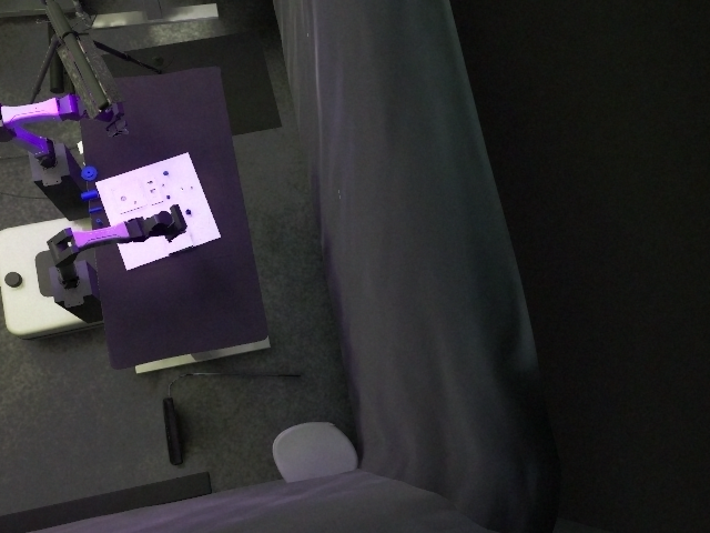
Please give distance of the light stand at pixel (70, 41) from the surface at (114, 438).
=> 1.89 m.
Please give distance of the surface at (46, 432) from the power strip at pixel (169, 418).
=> 0.57 m.
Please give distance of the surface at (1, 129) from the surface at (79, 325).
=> 1.14 m.
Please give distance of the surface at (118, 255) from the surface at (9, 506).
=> 1.38 m.
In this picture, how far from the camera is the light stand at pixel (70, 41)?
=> 2.24 m.
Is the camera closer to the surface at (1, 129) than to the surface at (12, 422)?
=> Yep.
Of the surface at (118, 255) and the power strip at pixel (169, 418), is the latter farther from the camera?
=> Yep.
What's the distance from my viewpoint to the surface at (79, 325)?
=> 3.25 m.
